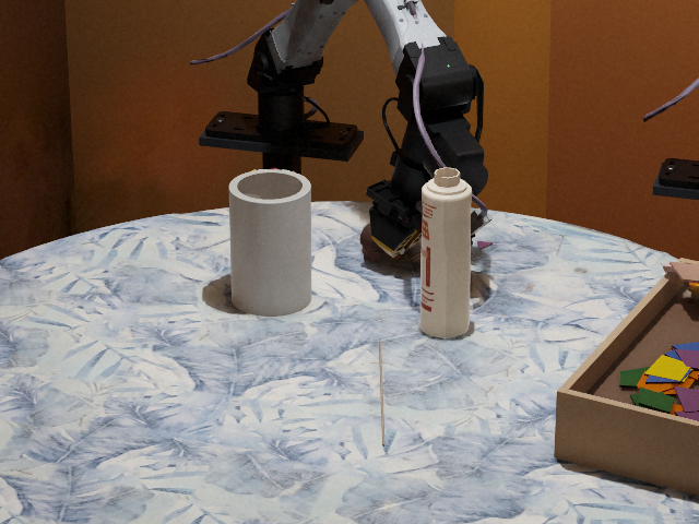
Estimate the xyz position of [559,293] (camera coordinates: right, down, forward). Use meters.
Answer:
(0.253, 0.037, 2.973)

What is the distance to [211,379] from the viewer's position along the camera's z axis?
2.78 m

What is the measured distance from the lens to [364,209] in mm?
3188

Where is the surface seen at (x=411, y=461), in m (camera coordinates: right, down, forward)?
(0.065, 0.211, 2.619)

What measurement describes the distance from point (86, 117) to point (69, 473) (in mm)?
1534

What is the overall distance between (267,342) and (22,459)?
1.195ft

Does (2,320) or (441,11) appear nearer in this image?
(2,320)

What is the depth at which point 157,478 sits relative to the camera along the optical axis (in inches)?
101.88

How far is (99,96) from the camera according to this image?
4.03 metres

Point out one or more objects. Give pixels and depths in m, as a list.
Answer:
- tumbler [269, 202]: 2.852 m
- cream bottle [443, 251]: 2.816 m

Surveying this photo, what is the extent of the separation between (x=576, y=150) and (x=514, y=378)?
925 millimetres

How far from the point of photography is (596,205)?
3.67 metres

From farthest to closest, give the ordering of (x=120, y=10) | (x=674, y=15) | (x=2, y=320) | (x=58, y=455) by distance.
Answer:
1. (x=120, y=10)
2. (x=674, y=15)
3. (x=2, y=320)
4. (x=58, y=455)

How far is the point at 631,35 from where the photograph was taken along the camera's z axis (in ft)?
11.59

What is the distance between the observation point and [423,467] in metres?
2.61

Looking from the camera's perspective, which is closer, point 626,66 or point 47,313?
point 47,313

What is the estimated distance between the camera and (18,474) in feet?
8.52

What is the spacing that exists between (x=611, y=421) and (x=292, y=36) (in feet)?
2.80
